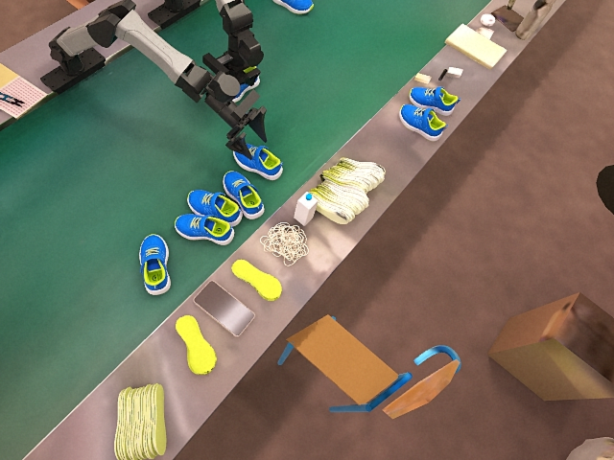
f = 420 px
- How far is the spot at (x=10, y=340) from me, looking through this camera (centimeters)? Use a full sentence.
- The spot at (x=10, y=340) appears at a camera distance of 104.8 centimetres.
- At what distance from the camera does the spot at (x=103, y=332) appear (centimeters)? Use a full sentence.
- The distance from the camera to the spot at (x=103, y=332) comes out to 108.3 centimetres.
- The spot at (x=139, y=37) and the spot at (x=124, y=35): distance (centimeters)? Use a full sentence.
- As the crow flies, the spot at (x=139, y=37) to the spot at (x=124, y=35) is 4.2 centimetres.
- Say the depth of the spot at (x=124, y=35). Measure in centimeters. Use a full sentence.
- Seen from the camera, the spot at (x=124, y=35) lies at a depth of 105.1 centimetres.
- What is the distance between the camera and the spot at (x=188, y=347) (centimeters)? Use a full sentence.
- The spot at (x=188, y=347) sits 104.4 centimetres from the camera.
